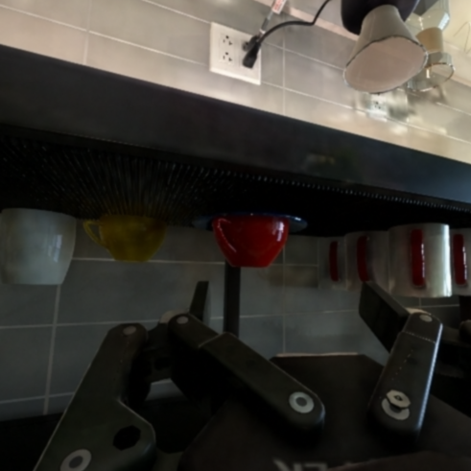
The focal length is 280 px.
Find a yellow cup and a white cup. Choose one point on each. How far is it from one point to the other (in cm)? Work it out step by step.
Yellow cup: at (128, 245), depth: about 38.6 cm
White cup: at (35, 249), depth: about 35.3 cm
Gap across the image: about 10.3 cm
Depth gap = 38.6 - 35.3 = 3.3 cm
Total distance = sqrt(gap across the image^2 + depth gap^2) = sqrt(10.3^2 + 3.3^2) = 10.8 cm
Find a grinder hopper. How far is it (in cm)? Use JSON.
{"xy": [404, 58], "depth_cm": 52.1}
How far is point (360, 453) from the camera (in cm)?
6.5
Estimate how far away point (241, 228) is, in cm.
30.9
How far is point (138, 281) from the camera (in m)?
0.49
